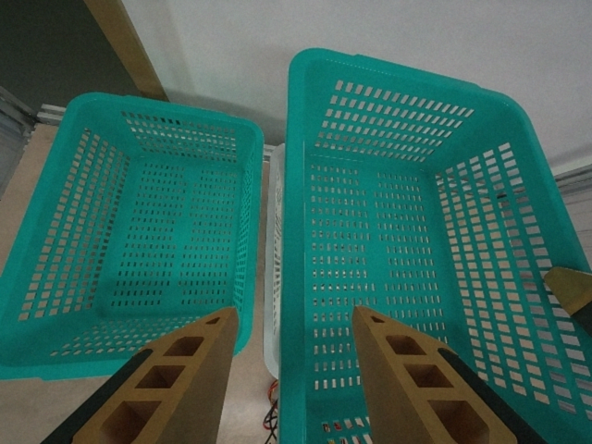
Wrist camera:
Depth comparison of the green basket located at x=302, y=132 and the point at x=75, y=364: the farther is the point at x=75, y=364.
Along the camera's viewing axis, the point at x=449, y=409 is 5.4 centimetres out.
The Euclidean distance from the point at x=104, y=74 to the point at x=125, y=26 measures 140.6 centimetres.
